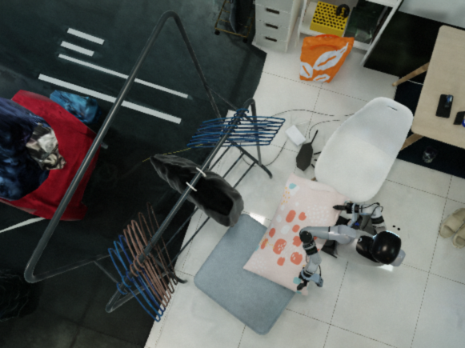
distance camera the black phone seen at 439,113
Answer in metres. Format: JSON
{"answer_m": 1.7}
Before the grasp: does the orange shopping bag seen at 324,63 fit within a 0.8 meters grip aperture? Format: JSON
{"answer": true}
